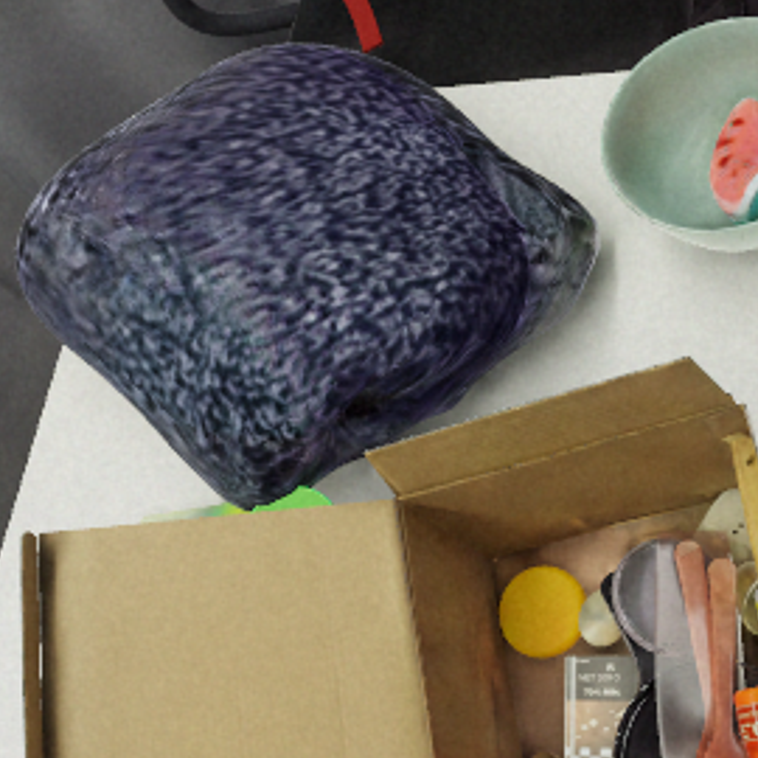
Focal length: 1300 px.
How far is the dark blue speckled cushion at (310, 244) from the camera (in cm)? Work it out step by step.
Actual span ≈ 30.9 cm
Opposite edges: (140, 415), (451, 104)
Apparent span = √((451 - 140)² + (415 - 104)²) = 440 px
Distance = focal length × actual span / apparent span = 1300 × 30.9 / 440 = 91.3 cm
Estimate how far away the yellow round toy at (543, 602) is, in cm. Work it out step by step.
Actual span ≈ 5.7 cm
Opposite edges: (543, 567), (543, 656)
Apparent span = 656 - 567 = 89 px
Distance = focal length × actual span / apparent span = 1300 × 5.7 / 89 = 83.3 cm
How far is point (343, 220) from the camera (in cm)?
82.9
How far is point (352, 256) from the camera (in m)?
0.814
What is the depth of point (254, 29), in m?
1.581
